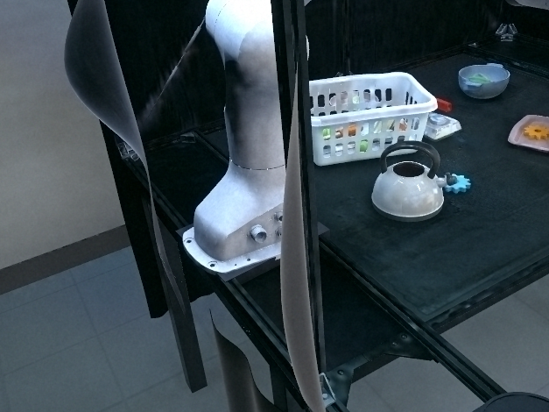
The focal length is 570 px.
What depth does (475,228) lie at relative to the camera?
947 mm

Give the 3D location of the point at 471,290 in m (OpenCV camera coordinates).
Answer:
(0.284, 0.122, 0.826)

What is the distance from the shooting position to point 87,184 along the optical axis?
206.9 centimetres

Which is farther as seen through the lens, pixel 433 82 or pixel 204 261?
pixel 433 82

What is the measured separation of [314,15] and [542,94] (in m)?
0.577

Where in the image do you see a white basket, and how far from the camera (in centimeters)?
[338,122], 107.1 centimeters

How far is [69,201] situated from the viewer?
6.769 ft

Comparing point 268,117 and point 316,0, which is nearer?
point 268,117

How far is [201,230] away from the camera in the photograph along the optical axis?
895 mm

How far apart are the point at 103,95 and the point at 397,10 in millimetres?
934

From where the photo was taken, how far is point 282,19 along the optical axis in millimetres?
439

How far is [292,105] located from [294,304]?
0.165 m

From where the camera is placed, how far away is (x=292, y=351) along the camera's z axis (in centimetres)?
44.2

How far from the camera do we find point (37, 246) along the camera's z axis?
207.9 centimetres

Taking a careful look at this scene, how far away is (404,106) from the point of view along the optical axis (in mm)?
1081

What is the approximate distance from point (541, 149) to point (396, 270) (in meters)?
0.467

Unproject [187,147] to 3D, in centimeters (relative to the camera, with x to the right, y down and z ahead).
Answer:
(-19.7, -13.2, 128.1)

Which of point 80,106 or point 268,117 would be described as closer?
point 268,117
